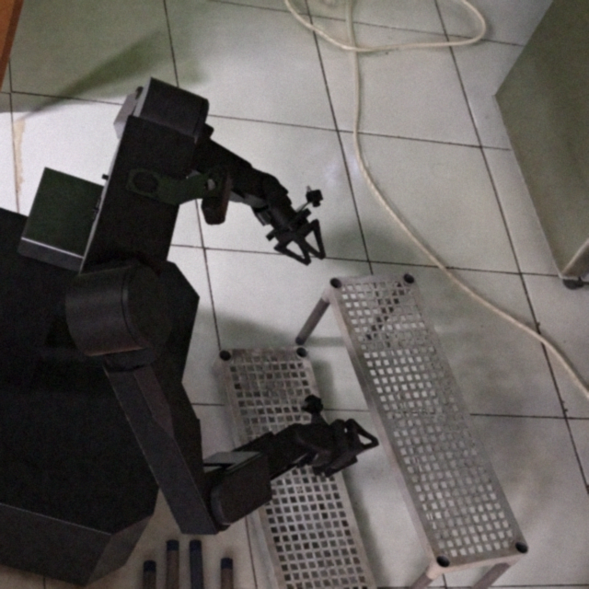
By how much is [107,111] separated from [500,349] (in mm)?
1054

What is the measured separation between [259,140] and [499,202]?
2.072 ft

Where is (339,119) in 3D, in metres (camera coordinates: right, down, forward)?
(0.111, -0.435, 3.471)

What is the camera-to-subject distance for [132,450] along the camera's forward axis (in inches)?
95.93

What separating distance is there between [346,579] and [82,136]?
1170mm

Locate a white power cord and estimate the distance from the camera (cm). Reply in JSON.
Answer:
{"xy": [541, 338], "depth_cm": 324.9}

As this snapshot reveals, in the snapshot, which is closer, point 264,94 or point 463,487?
point 463,487

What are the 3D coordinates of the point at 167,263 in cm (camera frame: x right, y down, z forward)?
(-24.6, -6.0, 270.5)

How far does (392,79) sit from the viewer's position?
3625 millimetres

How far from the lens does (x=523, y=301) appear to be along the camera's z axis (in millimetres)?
3320

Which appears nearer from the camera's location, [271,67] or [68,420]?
[68,420]

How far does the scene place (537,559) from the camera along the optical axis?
9.513 feet

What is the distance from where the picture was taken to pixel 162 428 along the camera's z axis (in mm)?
2069

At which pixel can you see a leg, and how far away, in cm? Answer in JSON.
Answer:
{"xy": [304, 335], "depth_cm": 298.5}

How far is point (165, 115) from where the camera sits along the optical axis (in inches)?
87.50

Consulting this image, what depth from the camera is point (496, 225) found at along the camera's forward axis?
11.289 feet

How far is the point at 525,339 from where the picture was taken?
325.1cm

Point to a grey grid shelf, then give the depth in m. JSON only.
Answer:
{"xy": [270, 553], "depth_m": 2.646}

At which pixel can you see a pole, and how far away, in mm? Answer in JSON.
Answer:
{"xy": [146, 579], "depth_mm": 2551}

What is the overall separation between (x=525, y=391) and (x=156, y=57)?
1.184m

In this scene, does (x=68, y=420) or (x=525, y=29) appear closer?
(x=68, y=420)
